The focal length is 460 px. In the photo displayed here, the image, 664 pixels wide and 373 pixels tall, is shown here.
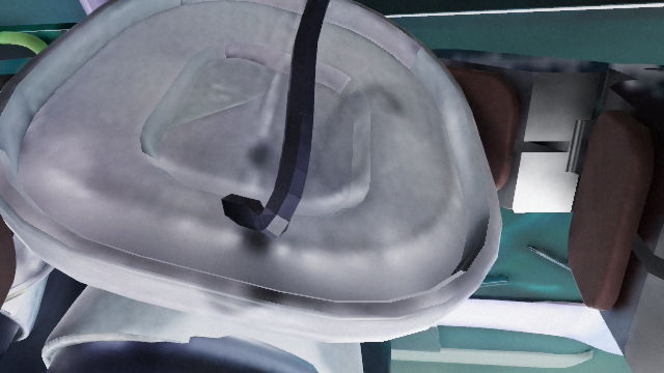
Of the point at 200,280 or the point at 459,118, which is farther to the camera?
the point at 459,118

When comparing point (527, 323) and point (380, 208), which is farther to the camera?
point (527, 323)

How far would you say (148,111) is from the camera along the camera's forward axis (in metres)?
0.096

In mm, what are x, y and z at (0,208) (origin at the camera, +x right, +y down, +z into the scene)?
(-49, 3, 69)

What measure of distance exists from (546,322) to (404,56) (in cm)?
35.8

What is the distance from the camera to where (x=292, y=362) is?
122 mm

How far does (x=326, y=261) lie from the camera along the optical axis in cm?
8.2

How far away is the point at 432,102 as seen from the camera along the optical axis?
117 mm

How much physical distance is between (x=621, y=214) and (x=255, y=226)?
5.3 cm

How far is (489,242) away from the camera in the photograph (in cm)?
8.3

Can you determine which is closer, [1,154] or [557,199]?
[1,154]

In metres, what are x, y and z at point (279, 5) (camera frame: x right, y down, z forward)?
(-0.015, -0.051, 0.131)

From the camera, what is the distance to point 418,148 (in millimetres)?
106

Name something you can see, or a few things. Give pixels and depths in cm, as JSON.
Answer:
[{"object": "thin strip", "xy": [479, 356], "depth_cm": 48.7}]

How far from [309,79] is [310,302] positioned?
38 millimetres

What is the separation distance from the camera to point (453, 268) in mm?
87

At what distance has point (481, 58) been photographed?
0.119m

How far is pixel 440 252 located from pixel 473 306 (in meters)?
0.331
